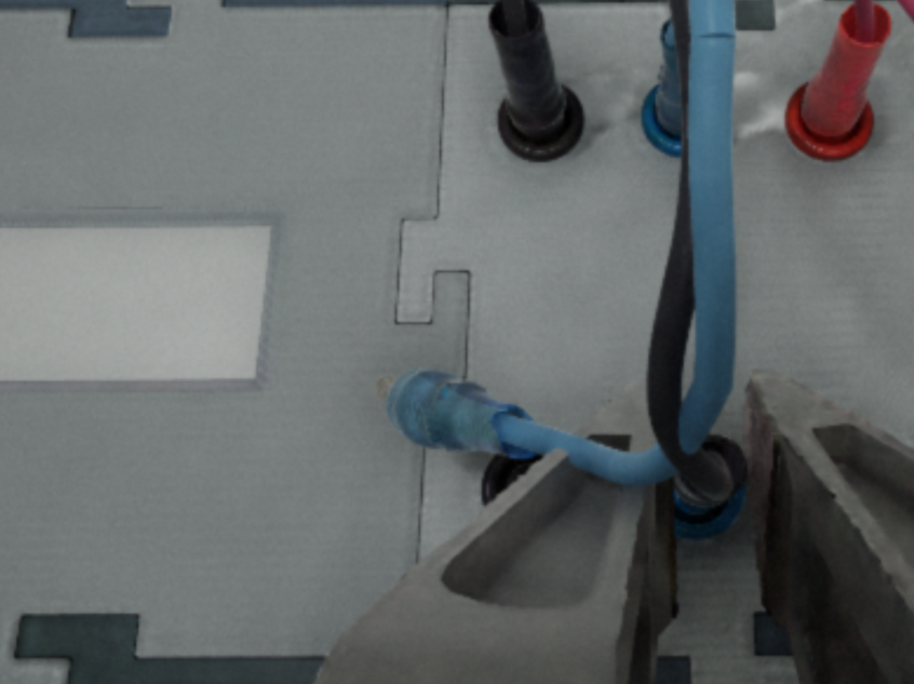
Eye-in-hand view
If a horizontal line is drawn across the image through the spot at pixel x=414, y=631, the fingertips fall above it.
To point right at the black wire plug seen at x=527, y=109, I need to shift 0.9 in to the left and 1.0 in up.
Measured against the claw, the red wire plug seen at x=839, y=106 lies right.
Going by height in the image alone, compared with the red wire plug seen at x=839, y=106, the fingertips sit lower.
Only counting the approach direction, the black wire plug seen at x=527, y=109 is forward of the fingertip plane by 1.6 in.
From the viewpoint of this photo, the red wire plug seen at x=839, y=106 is 6.5 in away.
